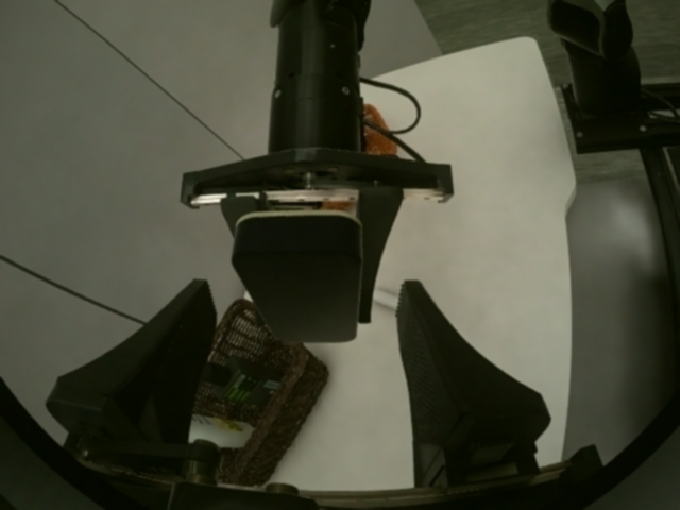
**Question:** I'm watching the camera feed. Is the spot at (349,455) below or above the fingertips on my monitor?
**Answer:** The spot at (349,455) appears below the fingertips in the image.

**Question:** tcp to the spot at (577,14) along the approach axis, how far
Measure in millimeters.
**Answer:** ~263 millimeters.

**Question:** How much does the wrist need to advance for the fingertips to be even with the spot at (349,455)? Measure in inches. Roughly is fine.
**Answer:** ~4 inches.

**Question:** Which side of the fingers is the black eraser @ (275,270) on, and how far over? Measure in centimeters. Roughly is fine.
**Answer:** Left: 1 centimeter.

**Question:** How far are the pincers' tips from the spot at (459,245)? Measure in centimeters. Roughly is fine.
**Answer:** ~39 centimeters.

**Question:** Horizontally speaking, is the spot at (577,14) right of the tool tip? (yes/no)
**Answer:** Yes.

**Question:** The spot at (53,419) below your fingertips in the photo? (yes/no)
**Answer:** Yes.

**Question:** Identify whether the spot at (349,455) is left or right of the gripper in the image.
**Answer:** Right.

